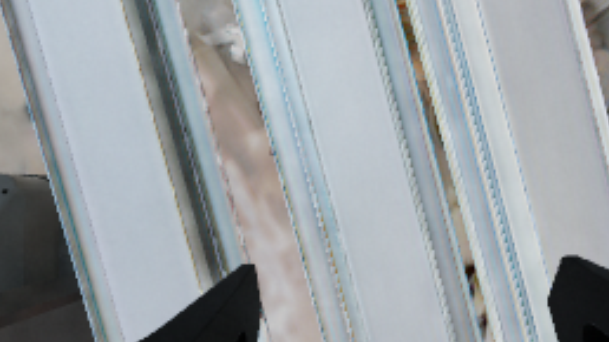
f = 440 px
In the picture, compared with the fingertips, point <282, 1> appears higher.
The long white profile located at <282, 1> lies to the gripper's left.
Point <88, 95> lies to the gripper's left.
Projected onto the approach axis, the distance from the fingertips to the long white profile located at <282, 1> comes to 161 millimetres.
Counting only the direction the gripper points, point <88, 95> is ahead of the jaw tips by 129 millimetres.
